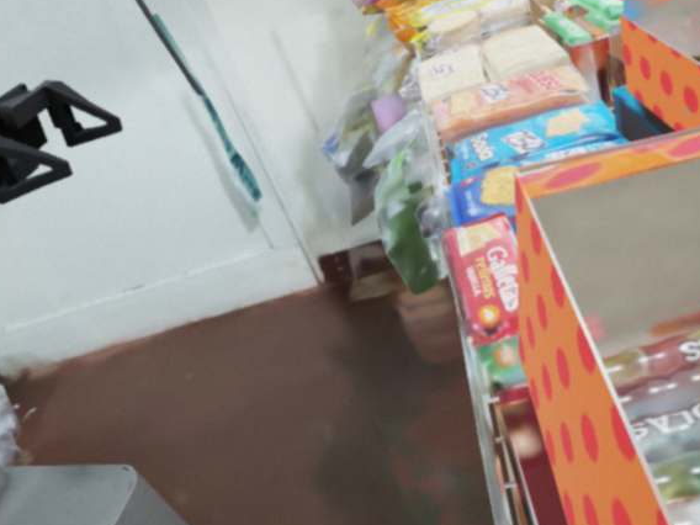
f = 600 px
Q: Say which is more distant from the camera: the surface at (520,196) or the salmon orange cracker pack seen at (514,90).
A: The salmon orange cracker pack seen at (514,90)
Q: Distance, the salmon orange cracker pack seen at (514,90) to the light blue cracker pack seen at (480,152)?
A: ~78 mm
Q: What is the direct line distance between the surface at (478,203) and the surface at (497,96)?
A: ~137 mm
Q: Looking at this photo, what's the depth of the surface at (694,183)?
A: ~224 mm
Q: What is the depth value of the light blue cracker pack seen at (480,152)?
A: ~428 mm
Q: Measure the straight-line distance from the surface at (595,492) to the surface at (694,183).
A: ~129 mm
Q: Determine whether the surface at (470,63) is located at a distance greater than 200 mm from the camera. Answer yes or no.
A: Yes
